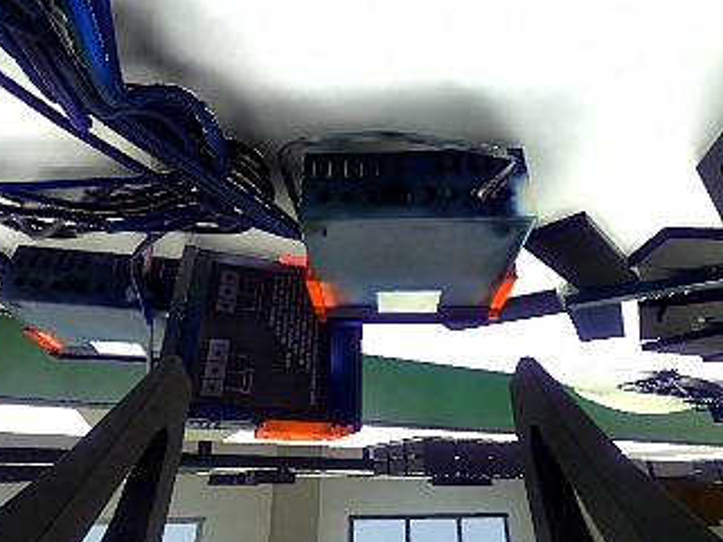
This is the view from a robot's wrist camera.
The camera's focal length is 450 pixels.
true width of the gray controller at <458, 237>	71 mm
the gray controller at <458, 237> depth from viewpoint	143 mm
